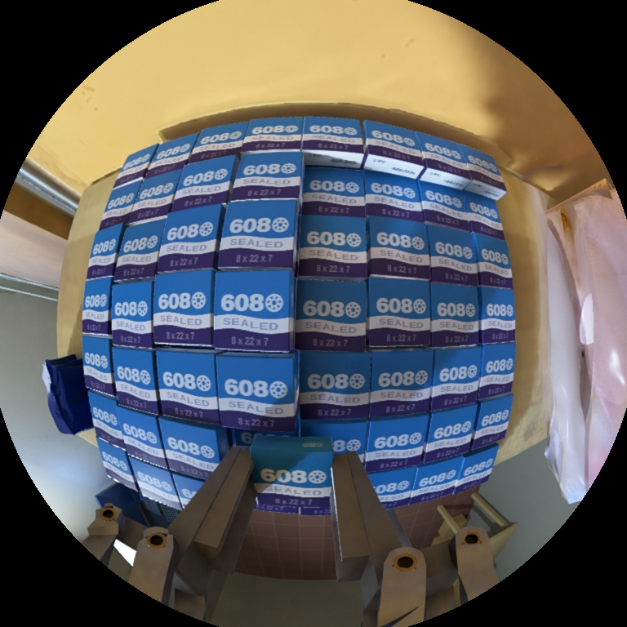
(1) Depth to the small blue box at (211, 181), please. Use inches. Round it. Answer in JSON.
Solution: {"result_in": 4}
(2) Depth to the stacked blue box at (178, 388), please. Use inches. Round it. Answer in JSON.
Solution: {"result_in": 4}
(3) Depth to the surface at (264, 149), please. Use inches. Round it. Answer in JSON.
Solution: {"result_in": 4}
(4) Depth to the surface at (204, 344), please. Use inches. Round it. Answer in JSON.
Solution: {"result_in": 4}
